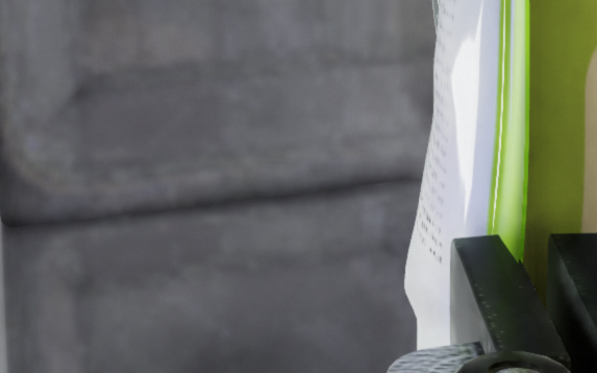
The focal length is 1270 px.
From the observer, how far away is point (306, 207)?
503 millimetres

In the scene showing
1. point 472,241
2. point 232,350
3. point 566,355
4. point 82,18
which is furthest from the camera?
point 82,18

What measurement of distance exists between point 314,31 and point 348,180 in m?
0.06

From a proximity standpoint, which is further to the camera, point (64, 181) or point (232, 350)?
point (64, 181)

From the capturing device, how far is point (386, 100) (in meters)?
0.51

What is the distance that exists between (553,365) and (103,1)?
1.242 feet

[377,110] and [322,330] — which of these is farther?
[377,110]

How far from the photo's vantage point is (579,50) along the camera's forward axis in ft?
0.56

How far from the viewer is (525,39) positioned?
14.9 cm

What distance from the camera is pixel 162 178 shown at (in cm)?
49.3

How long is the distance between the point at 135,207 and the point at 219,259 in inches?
1.53

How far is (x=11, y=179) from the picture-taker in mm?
479

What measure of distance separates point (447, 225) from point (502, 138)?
1.9cm

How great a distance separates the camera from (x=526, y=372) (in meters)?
0.12

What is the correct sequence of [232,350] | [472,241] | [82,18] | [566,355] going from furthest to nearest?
[82,18] → [232,350] → [472,241] → [566,355]

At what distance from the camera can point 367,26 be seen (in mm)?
509

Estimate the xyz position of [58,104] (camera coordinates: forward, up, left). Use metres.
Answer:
(0.486, 0.031, 0.092)

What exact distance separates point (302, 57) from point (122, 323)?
12.9 cm

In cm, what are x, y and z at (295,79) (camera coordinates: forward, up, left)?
(50.9, 4.3, 0.1)

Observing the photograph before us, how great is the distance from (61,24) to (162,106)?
0.05 m

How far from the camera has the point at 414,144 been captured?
51.1 cm

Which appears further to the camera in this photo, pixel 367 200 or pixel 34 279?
pixel 367 200

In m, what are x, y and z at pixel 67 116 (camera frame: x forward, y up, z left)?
(0.489, 0.027, 0.089)
